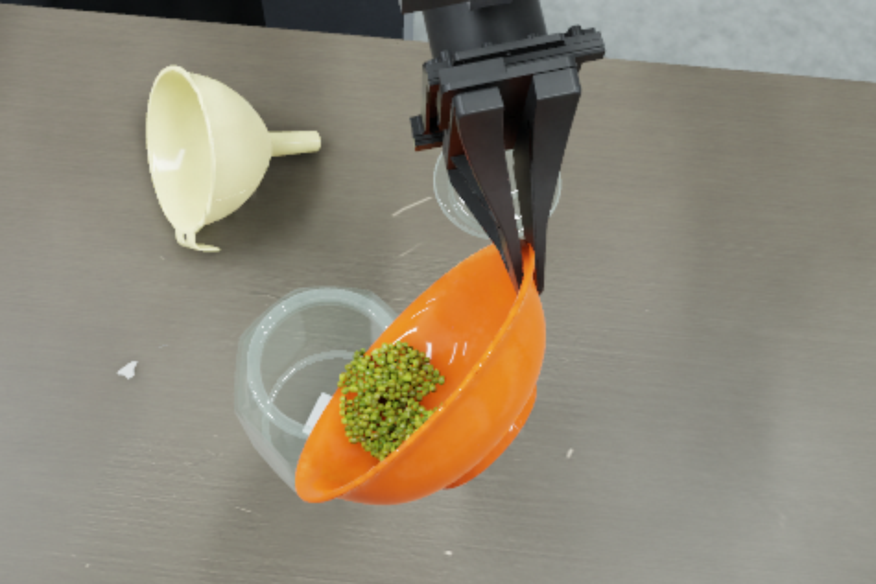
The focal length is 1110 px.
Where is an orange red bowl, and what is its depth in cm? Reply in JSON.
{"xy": [493, 384], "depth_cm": 50.7}
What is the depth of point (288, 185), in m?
0.847
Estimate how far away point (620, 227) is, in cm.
83.6
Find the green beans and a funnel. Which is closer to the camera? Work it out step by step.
Green beans: at (351, 435), depth ≈ 61.9 cm
Funnel: at (225, 166), depth ≈ 75.6 cm
Depths: 61.9 < 75.6
Closer: green beans
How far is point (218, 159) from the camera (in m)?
0.750
